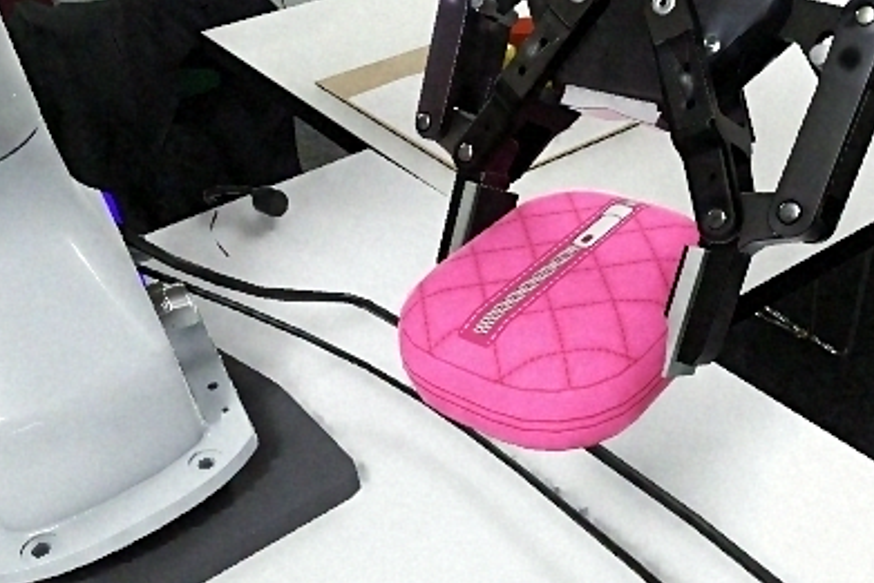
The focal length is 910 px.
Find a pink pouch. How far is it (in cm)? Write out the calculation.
Pixel: (513, 304)
Edges: (409, 290), (668, 338)
Span in the image = √((668 − 409)² + (338 − 290)²) = 263 px
Real span ≈ 7.5 cm
Distance = focal length × real span / span in the image = 910 × 7.5 / 263 = 26.0 cm
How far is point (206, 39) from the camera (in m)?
1.03
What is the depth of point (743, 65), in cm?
24.8
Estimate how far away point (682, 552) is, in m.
0.44
